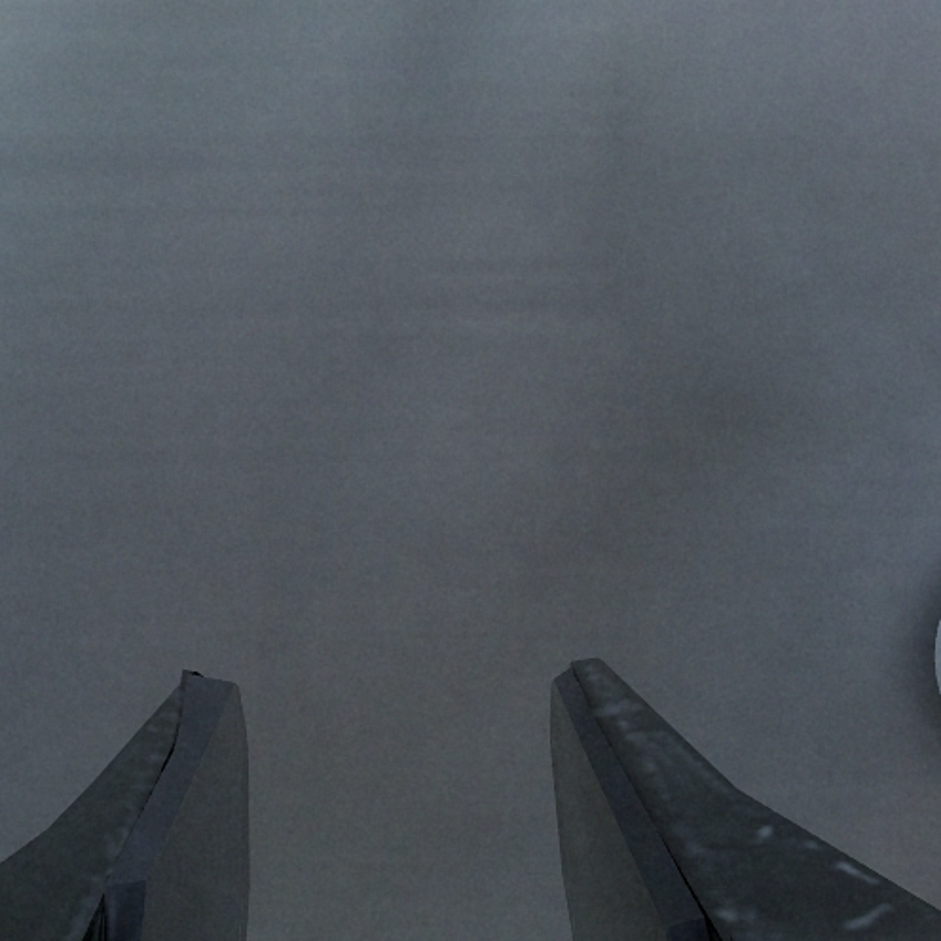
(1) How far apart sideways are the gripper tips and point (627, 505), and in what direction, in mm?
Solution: Right 52 mm.
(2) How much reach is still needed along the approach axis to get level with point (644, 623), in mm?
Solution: 100 mm.
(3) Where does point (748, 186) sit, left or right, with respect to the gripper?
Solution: Right.
